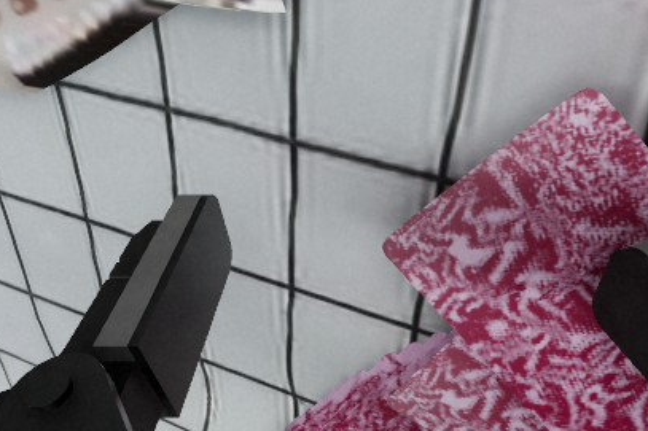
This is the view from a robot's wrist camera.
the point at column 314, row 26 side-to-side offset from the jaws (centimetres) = left by 2.2
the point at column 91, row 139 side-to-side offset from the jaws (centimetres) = left by 9.5
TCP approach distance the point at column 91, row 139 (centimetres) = 3.6
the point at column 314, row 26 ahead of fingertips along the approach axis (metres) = 0.020
